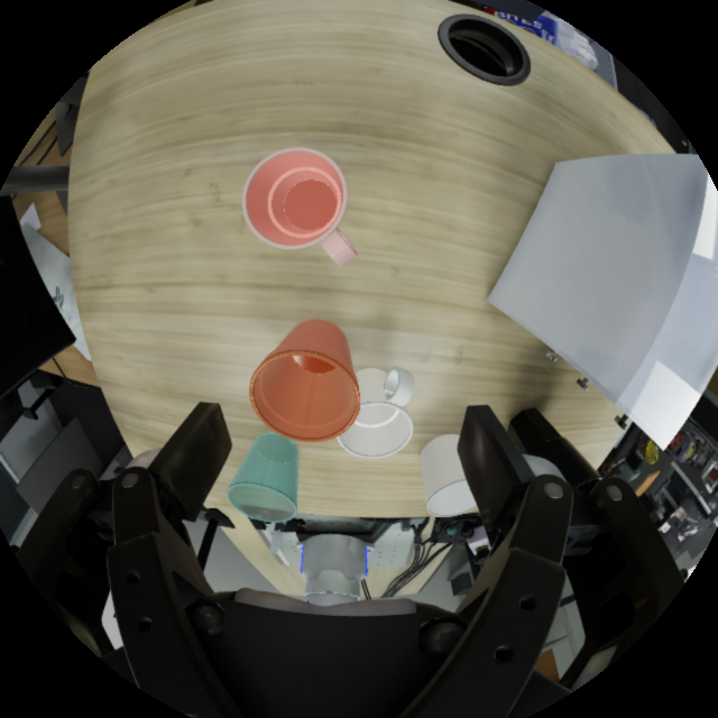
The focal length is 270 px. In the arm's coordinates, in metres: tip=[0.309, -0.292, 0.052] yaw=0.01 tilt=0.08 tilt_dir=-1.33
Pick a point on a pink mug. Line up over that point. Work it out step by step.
Pink mug: at (304, 204)
Where the gripper would land: (349, 301)
Error right in the image ≈ -0.034 m
Error up in the image ≈ 0.083 m
Image right, in the arm's axes = (cos(yaw), sin(yaw)) = (cos(0.01), sin(0.01)) = (1.000, 0.010)
Image up, in the arm's axes = (-sin(yaw), cos(yaw)) = (-0.010, 1.000)
Move = error right × image right + error up × image up = -0.034 × (1.000, 0.010) + 0.083 × (-0.010, 1.000) = (-0.035, 0.083) m
Goal = tip + move = (0.309, -0.292) + (-0.035, 0.083) = (0.274, -0.209) m
Distance to move = √((-0.035)² + 0.083²) = 0.090 m
Lined up before the move (within 0.02 m)? 0.090 ≥ 0.02, so no
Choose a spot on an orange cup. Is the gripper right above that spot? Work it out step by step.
Orange cup: at (314, 353)
Where the gripper would land: (349, 301)
Error right in the image ≈ -0.019 m
Error up in the image ≈ -0.007 m
Image right, in the arm's axes = (cos(yaw), sin(yaw)) = (cos(0.01), sin(0.01)) = (1.000, 0.010)
Image up, in the arm's axes = (-sin(yaw), cos(yaw)) = (-0.010, 1.000)
Move = error right × image right + error up × image up = -0.019 × (1.000, 0.010) + (-0.007) × (-0.010, 1.000) = (-0.019, -0.007) m
Goal = tip + move = (0.309, -0.292) + (-0.019, -0.007) = (0.290, -0.299) m
Distance to move = √((-0.019)² + (-0.007)²) = 0.02025 m
Lined up (within 0.02 m)? 0.02025 ≥ 0.02, so no
